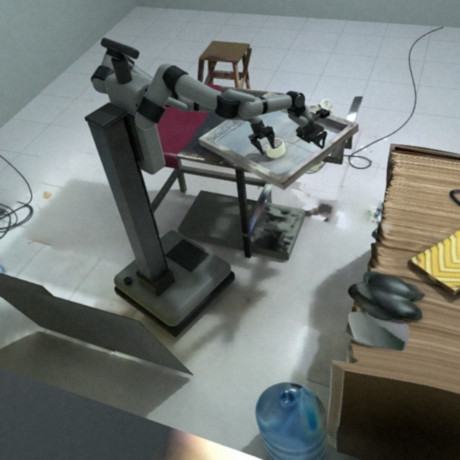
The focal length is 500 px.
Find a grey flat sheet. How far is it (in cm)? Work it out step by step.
Pixel: (364, 325)
Endpoints: (347, 324), (408, 338)
Size in pixels = sqrt((408 - 347)^2 + (338 - 324)^2) = 63 px
True size: about 19.0 cm
Distance = focal length * true size / size in pixels = 500 * 19.0 / 63 = 150.8 cm
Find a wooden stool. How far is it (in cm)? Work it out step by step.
Pixel: (236, 49)
Endpoints: (198, 62), (247, 66)
Size in pixels = sqrt((247 - 198)^2 + (66 - 62)^2) = 49 px
True size: about 32.8 cm
Distance = focal length * true size / size in pixels = 500 * 32.8 / 49 = 334.7 cm
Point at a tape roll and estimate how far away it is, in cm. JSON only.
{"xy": [279, 151], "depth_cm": 223.2}
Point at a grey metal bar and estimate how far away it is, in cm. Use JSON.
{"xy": [352, 114], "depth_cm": 235.5}
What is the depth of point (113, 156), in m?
1.965
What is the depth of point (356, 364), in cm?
152.3
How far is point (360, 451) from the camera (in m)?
2.024
